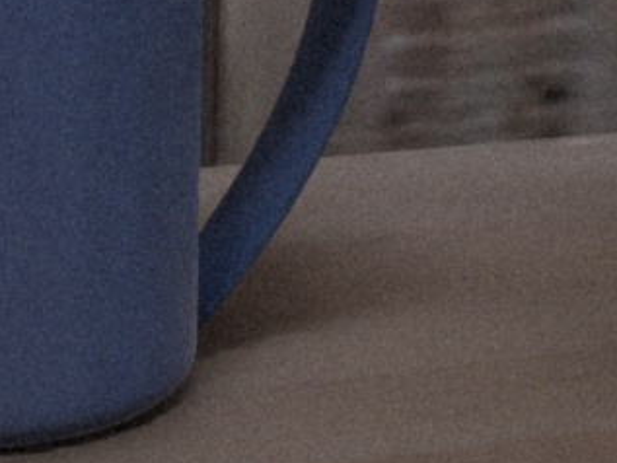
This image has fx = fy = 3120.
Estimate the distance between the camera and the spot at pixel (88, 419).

19.7 inches

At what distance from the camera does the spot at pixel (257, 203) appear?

21.3 inches

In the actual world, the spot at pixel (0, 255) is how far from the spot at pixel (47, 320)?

0.5 inches

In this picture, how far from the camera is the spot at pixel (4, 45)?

18.7 inches

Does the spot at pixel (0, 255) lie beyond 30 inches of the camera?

nope

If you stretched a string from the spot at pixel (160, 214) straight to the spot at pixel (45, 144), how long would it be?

1.1 inches

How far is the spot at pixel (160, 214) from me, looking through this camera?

19.8 inches

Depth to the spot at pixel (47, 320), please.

19.4 inches

